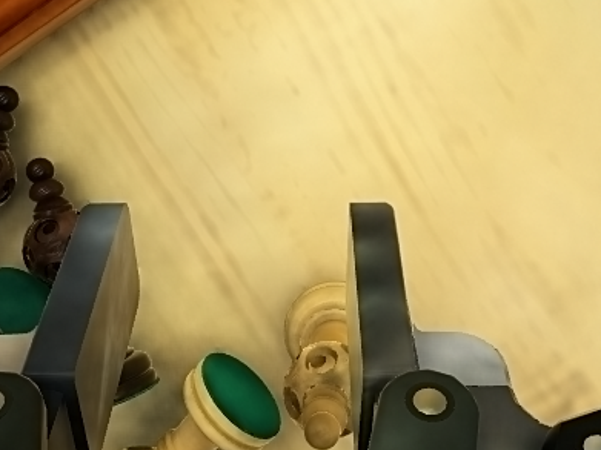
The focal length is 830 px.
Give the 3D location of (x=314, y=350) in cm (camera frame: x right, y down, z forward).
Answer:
(0.3, 2.9, 18.9)

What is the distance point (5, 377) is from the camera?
0.100m

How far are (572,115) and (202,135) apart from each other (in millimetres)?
100

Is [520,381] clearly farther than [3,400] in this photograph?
Yes

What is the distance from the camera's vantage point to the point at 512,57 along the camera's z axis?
216mm

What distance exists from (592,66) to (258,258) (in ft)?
0.340

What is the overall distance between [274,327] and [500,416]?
0.138 meters

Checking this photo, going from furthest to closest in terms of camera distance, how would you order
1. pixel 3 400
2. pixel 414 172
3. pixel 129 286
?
pixel 414 172 > pixel 129 286 > pixel 3 400

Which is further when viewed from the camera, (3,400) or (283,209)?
(283,209)

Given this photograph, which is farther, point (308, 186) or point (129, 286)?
point (308, 186)

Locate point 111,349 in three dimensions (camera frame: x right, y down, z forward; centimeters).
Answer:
(-2.8, 1.9, 12.5)

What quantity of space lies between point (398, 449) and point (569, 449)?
1.9cm

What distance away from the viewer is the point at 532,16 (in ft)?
0.701

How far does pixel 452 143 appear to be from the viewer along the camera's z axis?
222 mm

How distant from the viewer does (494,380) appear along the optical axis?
0.106 m

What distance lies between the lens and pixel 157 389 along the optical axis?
9.54 inches

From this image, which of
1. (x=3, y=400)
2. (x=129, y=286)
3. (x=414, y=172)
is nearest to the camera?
(x=3, y=400)

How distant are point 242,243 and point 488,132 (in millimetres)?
74

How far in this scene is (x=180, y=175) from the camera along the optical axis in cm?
23.0

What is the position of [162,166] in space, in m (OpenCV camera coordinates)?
(-0.038, -0.016, 0.229)

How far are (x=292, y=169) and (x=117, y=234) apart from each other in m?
0.104

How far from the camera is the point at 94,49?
8.85 inches

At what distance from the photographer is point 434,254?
22.8cm
